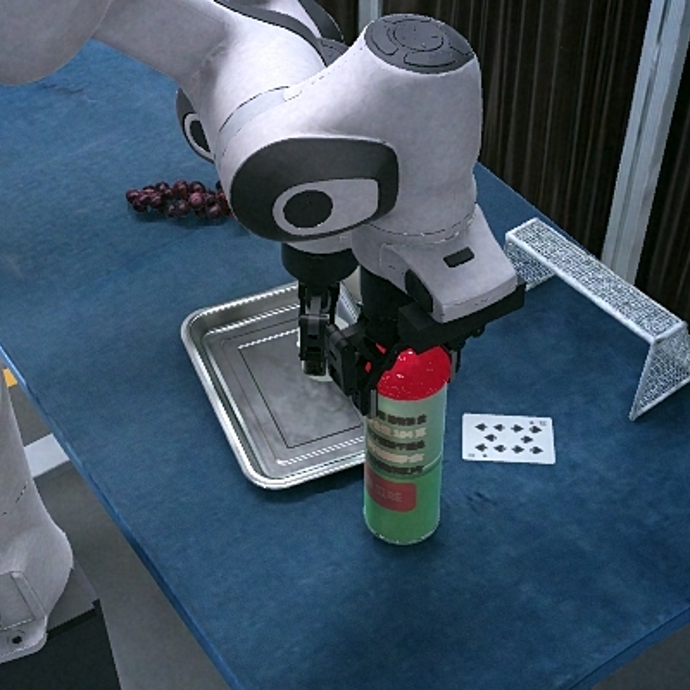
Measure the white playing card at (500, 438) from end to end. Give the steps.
Physical span ≈ 8.5 cm
Endpoints: (462, 436), (553, 441)
Apparent span = √((553 − 462)² + (441 − 436)²) = 91 px
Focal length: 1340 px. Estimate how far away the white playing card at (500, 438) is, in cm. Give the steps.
Depth = focal length × physical span ÷ apparent span = 1340 × 8.5 ÷ 91 = 125.2 cm
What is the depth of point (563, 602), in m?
1.161
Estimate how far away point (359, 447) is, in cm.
129.3
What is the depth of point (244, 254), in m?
1.496
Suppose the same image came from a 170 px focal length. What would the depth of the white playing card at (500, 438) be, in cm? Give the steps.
Depth = focal length × physical span ÷ apparent span = 170 × 8.5 ÷ 91 = 15.9 cm
